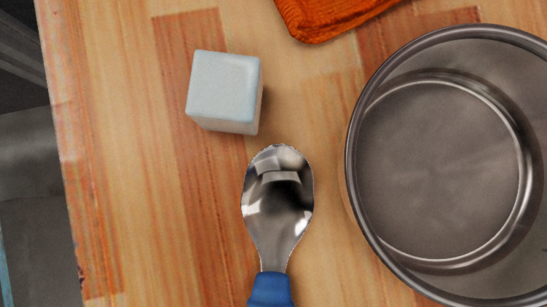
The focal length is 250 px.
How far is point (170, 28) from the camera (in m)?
0.113
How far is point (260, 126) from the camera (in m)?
0.112
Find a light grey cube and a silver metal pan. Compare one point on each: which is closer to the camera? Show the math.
Light grey cube: at (238, 89), depth ≈ 8.9 cm
Silver metal pan: at (495, 161), depth ≈ 11.3 cm
Comparison: 8.9 < 11.3
Closer to the camera: light grey cube
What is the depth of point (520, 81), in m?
0.100
